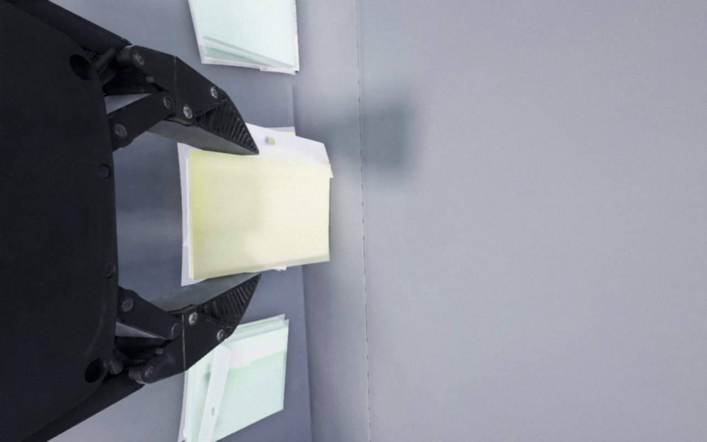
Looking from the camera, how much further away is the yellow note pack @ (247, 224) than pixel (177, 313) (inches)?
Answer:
Roughly 2.8 in farther from the camera.
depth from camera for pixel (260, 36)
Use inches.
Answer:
8.7 in, roughly.
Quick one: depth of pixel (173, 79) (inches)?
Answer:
4.2 in.
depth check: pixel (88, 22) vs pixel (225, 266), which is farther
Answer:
Pixel (225, 266), I'd say.
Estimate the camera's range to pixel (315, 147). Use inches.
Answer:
About 9.1 in from the camera.
